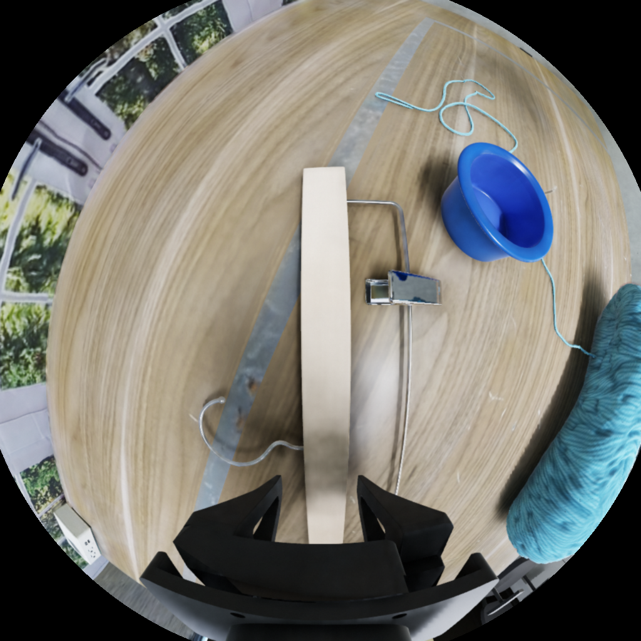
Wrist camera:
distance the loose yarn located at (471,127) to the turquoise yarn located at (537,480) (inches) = 13
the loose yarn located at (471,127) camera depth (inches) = 5
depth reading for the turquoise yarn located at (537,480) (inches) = 4
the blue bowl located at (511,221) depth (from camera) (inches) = 5
